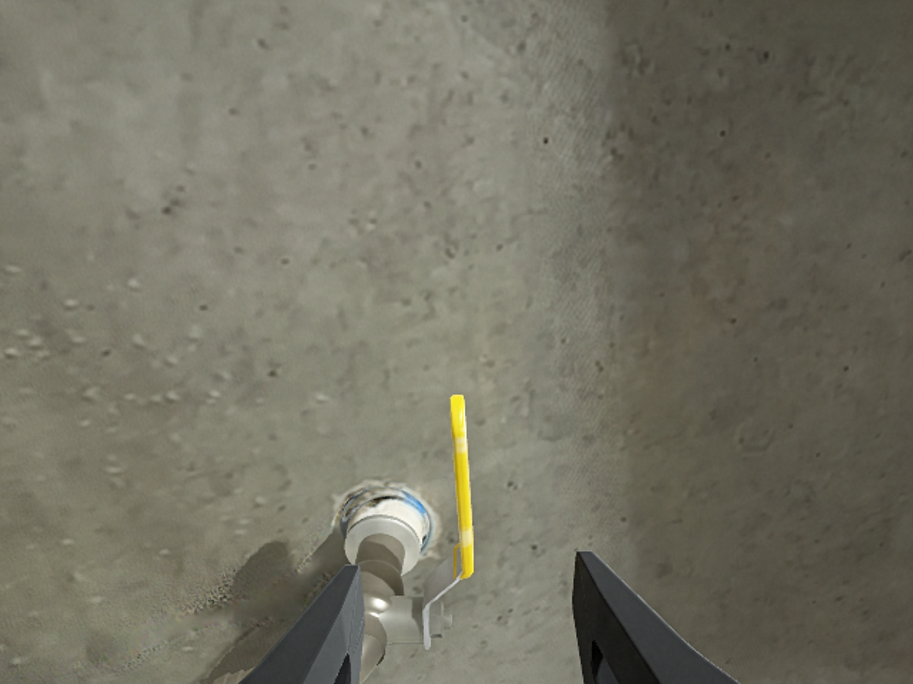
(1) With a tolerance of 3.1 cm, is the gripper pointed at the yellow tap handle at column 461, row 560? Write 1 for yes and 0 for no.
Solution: 0
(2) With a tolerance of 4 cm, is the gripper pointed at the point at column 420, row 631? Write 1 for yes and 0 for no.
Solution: 0
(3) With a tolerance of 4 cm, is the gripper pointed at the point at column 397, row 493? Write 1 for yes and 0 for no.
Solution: 0
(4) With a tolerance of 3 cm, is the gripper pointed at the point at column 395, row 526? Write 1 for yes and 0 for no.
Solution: 0
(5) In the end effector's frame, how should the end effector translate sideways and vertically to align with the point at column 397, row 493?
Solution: 2.5 cm left / 6.2 cm down
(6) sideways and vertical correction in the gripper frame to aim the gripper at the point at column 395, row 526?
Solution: 2.5 cm left / 6.6 cm down
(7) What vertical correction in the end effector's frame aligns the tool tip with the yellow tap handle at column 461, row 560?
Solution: 4.4 cm down
